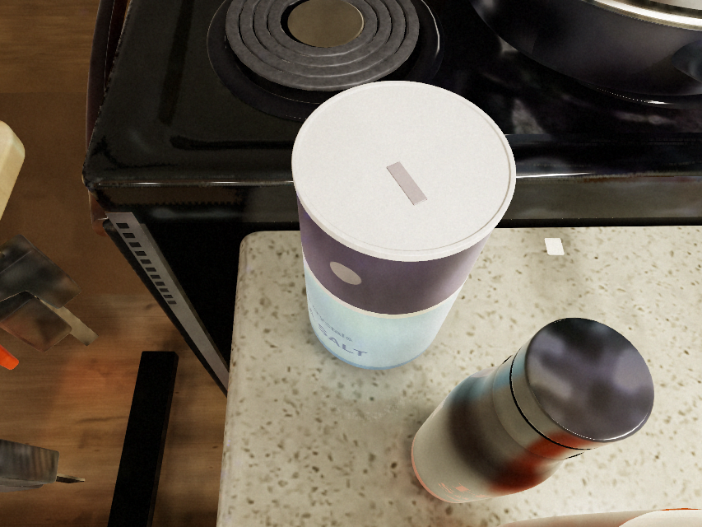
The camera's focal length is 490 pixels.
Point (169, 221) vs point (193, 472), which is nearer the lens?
Point (169, 221)

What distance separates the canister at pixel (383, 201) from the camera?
18 cm

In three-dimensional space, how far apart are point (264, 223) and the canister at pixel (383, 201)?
17 cm

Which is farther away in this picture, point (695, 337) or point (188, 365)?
Point (188, 365)

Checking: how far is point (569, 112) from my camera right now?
34 cm

